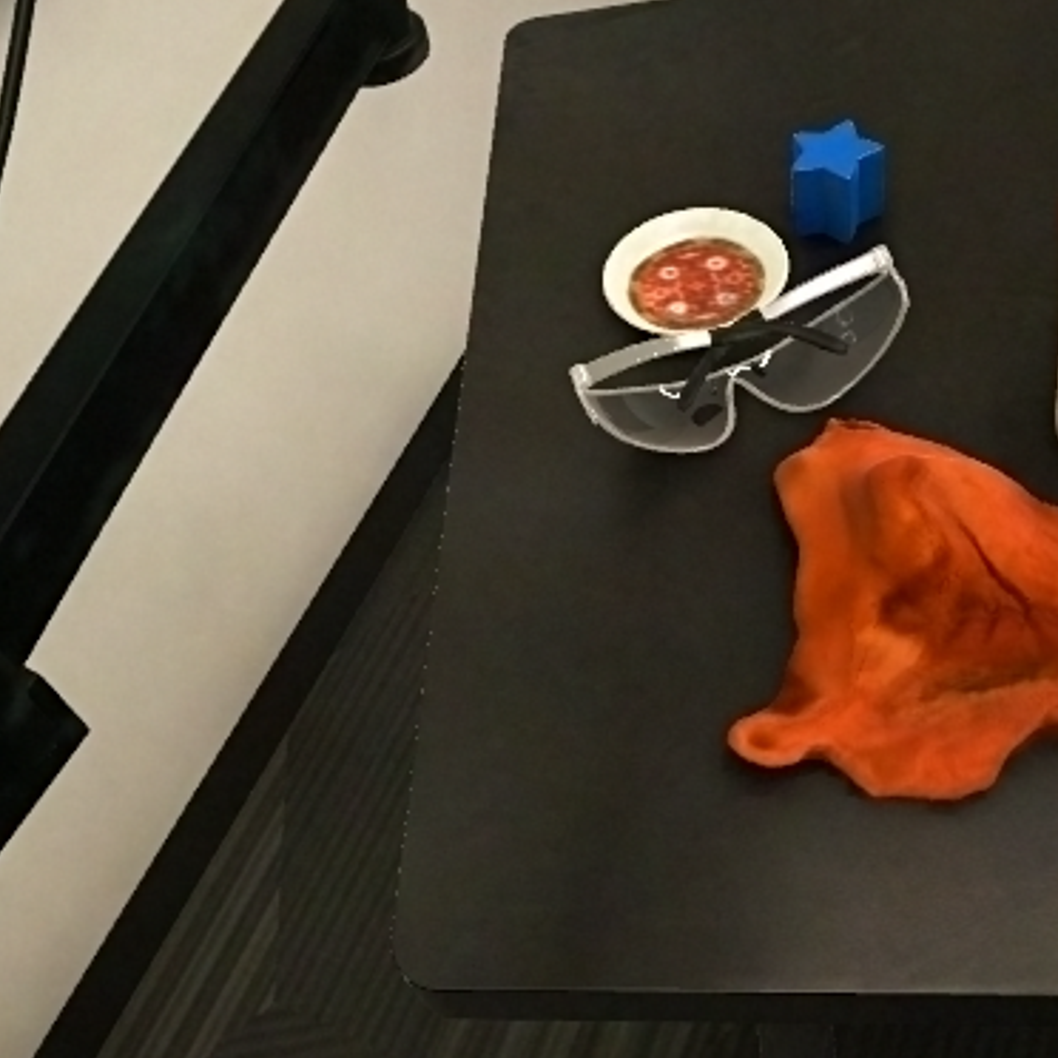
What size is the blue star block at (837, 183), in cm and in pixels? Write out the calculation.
True span ≈ 5.3 cm
Endpoints: (837, 125), (837, 238)
Span in the image = 238 − 125 = 113 px
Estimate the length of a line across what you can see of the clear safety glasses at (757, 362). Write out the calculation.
True span ≈ 14.0 cm
Endpoints: (600, 424), (909, 303)
Span in the image = √((909 − 600)² + (424 − 303)²) = 332 px
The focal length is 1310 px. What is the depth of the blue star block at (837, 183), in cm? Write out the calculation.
Depth = focal length × true span / span in the image = 1310 × 5.3 / 113 = 61.4 cm
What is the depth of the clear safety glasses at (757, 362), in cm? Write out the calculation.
Depth = focal length × true span / span in the image = 1310 × 14.0 / 332 = 55.2 cm
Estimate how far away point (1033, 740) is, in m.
0.45
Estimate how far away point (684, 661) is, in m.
0.51
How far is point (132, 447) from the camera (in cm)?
32.0
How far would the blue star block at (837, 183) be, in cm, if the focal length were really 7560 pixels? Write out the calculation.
Depth = focal length × true span / span in the image = 7560 × 5.3 / 113 = 354.6 cm
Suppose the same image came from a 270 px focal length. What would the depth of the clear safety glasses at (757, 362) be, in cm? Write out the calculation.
Depth = focal length × true span / span in the image = 270 × 14.0 / 332 = 11.4 cm
